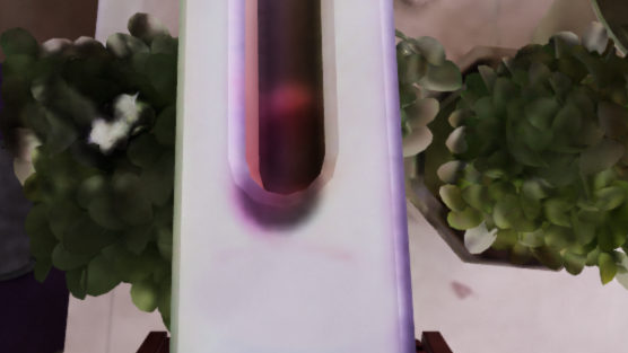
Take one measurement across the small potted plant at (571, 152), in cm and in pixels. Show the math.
Physical size ≈ 19.4 cm
Opposite edges: (550, 270), (595, 21)
Size in the image = √((595 - 550)² + (270 - 21)²) = 253 px
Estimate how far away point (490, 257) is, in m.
0.420
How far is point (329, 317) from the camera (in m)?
0.089
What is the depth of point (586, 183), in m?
0.315
